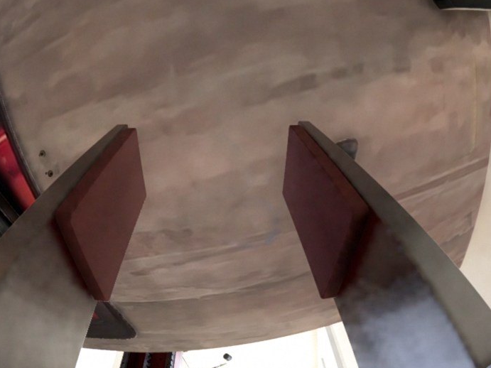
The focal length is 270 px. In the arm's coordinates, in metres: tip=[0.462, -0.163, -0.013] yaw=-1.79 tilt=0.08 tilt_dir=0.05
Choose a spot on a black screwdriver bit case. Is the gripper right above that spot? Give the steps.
Black screwdriver bit case: at (448, 0)
Spot straight below the gripper: (216, 119)
Offset right in the image ≈ 0.128 m
Offset up in the image ≈ 0.077 m
Image right, in the arm's axes = (cos(yaw), sin(yaw)) = (cos(-1.79), sin(-1.79)) = (-0.217, -0.976)
Image up, in the arm's axes = (-sin(yaw), cos(yaw)) = (0.976, -0.217)
Move = offset right × image right + offset up × image up = 0.128 × (-0.217, -0.976) + 0.077 × (0.976, -0.217) = (0.047, -0.142) m
New position = tip + move = (0.462, -0.163) + (0.047, -0.142) = (0.509, -0.305) m
Distance to move = √(0.047² + (-0.142)²) = 0.150 m
Lined up (within 0.02 m)? 0.150 ≥ 0.02, so no
